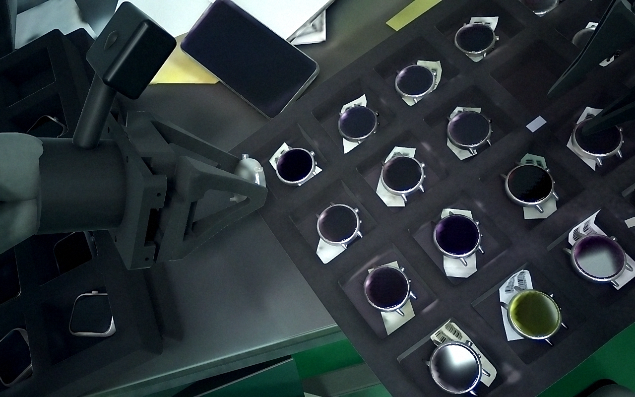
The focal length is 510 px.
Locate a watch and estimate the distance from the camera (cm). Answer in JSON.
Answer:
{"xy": [412, 89], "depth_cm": 50.6}

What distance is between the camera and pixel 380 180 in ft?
1.593

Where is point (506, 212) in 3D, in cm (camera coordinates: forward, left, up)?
(41.8, -15.6, -1.2)

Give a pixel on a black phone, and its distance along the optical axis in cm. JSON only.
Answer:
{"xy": [267, 74], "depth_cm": 55.8}

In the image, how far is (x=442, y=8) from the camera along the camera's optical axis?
51.5 cm

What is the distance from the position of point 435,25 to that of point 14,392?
503mm

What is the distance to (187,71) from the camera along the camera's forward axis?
61.4 centimetres

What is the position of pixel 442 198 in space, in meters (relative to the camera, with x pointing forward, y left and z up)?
(0.436, -0.107, 0.000)

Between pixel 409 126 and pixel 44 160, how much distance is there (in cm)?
30.6

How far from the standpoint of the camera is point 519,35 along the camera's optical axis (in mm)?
482

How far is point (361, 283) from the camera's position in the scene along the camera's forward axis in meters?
0.441

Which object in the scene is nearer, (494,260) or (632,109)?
(632,109)

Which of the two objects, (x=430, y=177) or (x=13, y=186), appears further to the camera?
(x=430, y=177)

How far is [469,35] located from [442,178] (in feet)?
0.519

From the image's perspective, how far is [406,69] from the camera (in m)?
0.517

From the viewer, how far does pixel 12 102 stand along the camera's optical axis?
569 millimetres

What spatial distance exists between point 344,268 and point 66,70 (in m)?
0.377

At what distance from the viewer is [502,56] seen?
0.477 metres

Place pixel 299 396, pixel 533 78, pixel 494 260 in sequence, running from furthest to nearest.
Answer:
pixel 299 396 → pixel 533 78 → pixel 494 260
